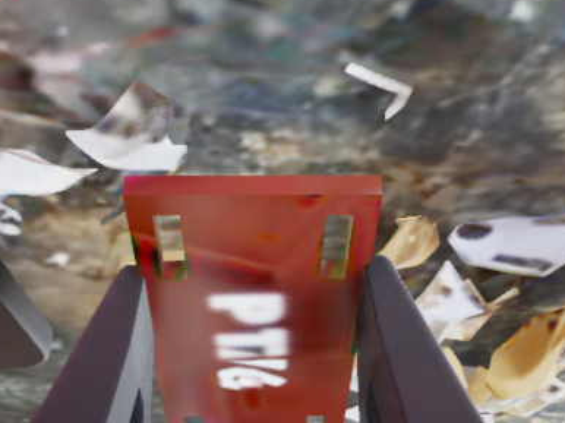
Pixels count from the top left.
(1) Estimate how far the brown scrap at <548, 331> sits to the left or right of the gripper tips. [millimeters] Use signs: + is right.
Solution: 74
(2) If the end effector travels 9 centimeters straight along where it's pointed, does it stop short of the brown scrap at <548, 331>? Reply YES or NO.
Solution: NO
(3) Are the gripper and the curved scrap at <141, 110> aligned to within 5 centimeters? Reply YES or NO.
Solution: YES
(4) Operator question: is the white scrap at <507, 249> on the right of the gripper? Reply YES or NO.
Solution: YES
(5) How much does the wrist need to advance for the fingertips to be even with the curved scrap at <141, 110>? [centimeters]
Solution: 5.9
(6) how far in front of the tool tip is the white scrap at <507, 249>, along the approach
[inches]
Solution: 2.4
